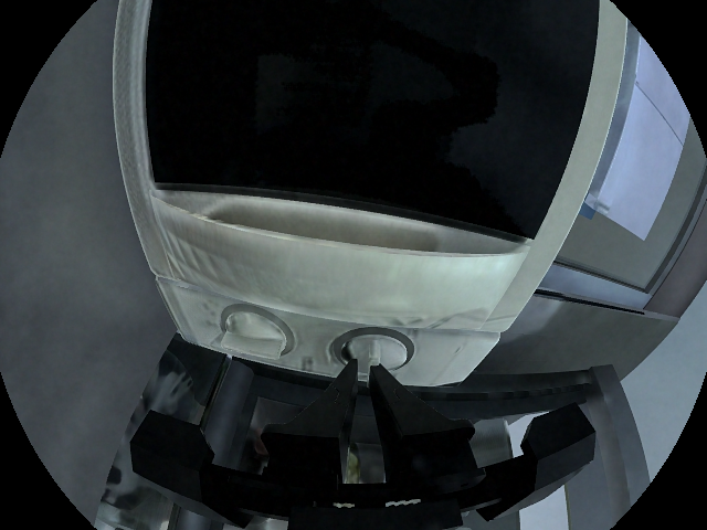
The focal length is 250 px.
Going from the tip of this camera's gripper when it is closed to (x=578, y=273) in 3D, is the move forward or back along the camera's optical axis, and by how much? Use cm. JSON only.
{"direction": "forward", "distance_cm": 34.6}

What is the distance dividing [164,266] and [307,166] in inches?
4.49

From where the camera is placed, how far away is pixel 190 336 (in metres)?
0.169

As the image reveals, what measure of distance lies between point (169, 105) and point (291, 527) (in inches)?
5.95

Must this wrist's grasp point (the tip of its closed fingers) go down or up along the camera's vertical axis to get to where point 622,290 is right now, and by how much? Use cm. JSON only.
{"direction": "down", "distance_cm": 2.9}

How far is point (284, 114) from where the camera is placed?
0.075 m

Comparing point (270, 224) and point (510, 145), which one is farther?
point (270, 224)

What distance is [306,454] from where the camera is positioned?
0.076m

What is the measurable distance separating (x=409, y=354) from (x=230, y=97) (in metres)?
0.161

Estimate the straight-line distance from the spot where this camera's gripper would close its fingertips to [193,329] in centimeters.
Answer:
12.9

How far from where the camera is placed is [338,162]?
0.279 feet

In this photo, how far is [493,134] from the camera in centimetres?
7.2

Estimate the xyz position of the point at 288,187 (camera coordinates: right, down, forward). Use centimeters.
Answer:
(-2.5, -3.0, 9.2)

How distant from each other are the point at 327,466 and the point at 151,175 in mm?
148

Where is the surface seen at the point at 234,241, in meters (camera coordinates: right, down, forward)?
(-0.042, -0.008, 0.083)

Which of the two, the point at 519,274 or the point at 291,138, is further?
the point at 519,274

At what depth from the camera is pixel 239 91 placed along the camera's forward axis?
0.069 metres

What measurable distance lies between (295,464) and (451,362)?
0.403ft

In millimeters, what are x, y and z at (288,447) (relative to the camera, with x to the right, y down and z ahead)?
(-24, 67, 75)

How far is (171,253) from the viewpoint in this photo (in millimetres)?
114

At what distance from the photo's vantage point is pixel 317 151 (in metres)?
0.083

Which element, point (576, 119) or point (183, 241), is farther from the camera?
point (183, 241)

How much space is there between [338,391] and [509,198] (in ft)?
0.358

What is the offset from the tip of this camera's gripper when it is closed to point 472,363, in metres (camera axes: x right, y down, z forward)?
(0.078, 0.011, 0.011)

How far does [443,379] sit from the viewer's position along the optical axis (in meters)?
0.172
